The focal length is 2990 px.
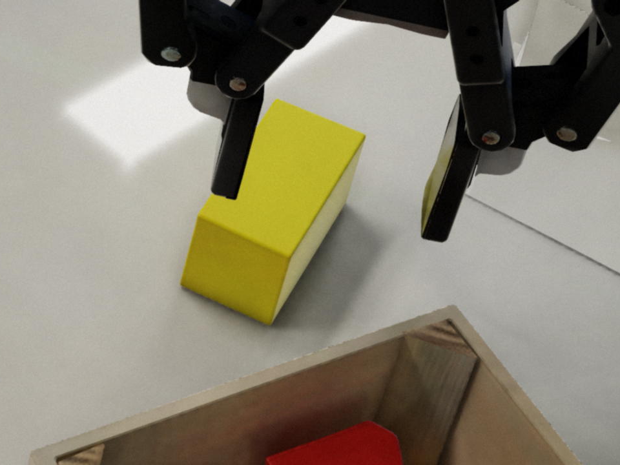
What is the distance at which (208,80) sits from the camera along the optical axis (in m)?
0.767

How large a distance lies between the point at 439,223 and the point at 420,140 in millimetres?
145

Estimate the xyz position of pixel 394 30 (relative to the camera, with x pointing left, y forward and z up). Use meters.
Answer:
(-0.027, 0.967, 0.065)

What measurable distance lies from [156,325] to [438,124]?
0.440 ft

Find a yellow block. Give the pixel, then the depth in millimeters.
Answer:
(280, 222), 853 millimeters

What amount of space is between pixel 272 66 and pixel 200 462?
4.14 inches

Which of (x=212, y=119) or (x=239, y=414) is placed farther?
(x=212, y=119)

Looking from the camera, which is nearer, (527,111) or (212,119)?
(527,111)

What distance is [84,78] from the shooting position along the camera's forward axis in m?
0.920

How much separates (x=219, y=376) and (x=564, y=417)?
0.334 feet

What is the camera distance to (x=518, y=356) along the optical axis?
87.8 centimetres

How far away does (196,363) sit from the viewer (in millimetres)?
848

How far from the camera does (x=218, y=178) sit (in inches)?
30.96

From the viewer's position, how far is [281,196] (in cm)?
86.0

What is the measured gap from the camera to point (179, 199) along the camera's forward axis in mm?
892

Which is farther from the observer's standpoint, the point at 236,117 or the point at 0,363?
the point at 0,363

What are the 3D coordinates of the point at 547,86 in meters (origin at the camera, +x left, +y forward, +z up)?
(-0.061, 0.768, 0.038)

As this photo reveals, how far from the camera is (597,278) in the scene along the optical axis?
0.908 meters
